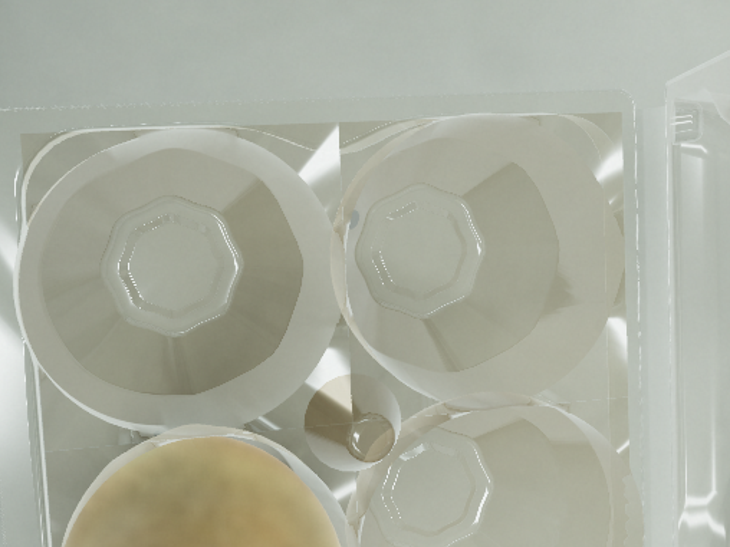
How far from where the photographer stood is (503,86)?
246 mm

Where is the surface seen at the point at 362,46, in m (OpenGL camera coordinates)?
(0.000, 0.043, -0.240)

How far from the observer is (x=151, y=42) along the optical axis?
0.231 meters

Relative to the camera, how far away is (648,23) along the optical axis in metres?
0.252

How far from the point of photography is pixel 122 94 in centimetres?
23.0

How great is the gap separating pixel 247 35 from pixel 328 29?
1.5cm

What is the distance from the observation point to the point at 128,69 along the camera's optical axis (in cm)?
23.0

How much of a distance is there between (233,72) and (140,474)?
0.080 meters

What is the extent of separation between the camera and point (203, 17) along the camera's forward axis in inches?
9.16

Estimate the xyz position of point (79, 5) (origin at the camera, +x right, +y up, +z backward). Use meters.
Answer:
(-0.051, 0.048, -0.228)

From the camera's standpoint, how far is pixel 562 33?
0.815 ft

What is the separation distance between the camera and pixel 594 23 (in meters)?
0.250

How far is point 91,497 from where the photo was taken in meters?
0.199

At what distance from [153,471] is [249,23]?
8.8 cm

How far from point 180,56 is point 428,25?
0.048m

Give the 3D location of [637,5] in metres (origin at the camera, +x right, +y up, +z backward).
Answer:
(0.055, 0.054, -0.251)
